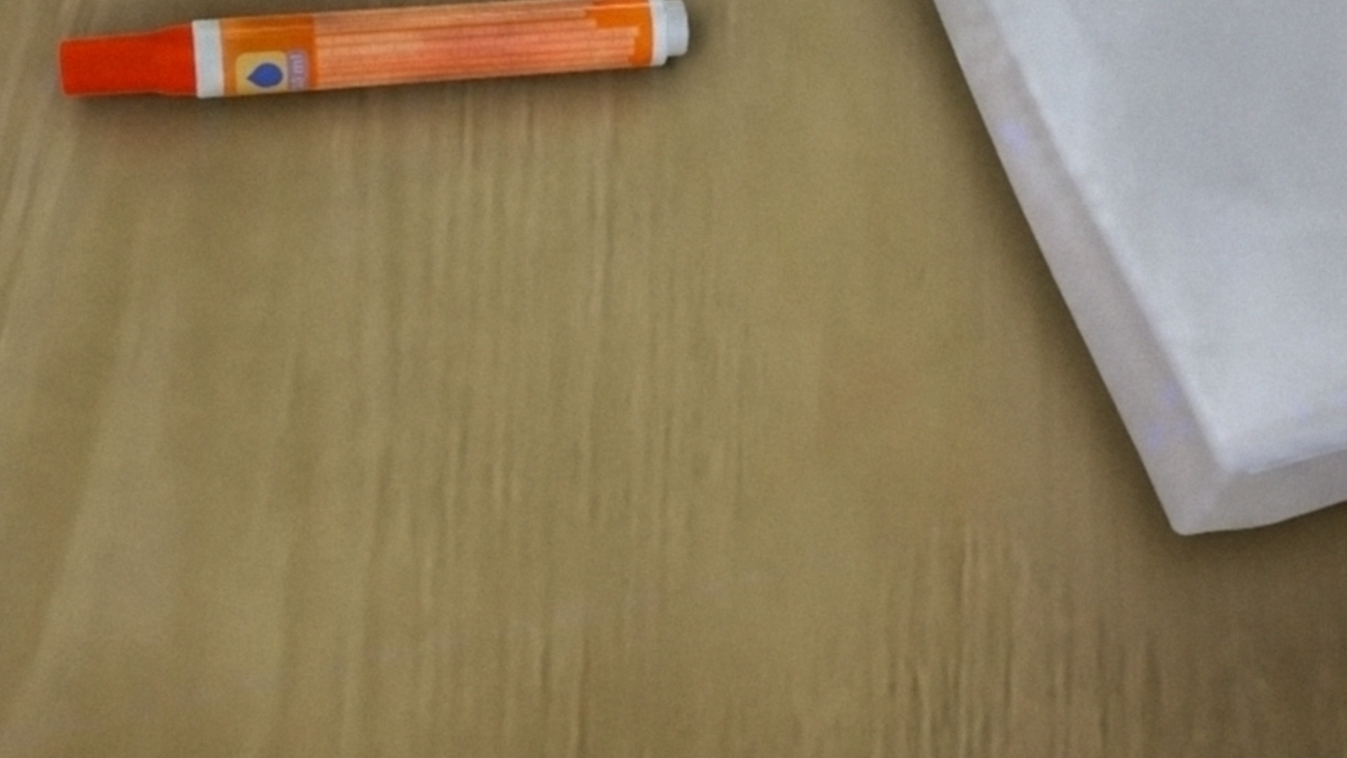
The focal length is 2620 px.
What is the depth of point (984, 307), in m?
0.544
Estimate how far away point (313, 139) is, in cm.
55.1
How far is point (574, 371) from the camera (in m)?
0.529
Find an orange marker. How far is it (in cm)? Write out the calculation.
Pixel: (241, 66)
Endpoints: (196, 59), (686, 24)
Span in pixels = √((686 − 196)² + (59 − 24)²) = 491 px
Physical span ≈ 10.4 cm
Depth = focal length × physical span ÷ span in pixels = 2620 × 10.4 ÷ 491 = 55.5 cm
